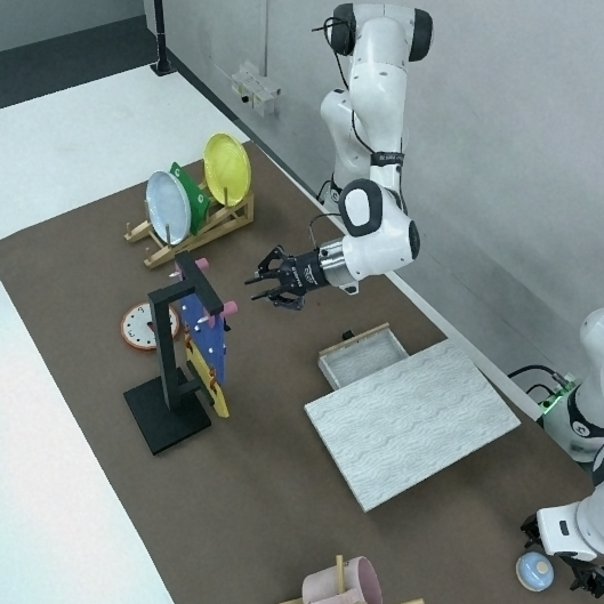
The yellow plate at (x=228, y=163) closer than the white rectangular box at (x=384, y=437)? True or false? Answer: false
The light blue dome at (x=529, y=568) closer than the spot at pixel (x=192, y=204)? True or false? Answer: true
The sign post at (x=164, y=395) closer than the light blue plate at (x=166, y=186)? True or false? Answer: true
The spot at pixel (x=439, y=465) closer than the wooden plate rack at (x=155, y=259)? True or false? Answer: true
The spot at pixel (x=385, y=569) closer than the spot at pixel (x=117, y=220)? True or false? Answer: true
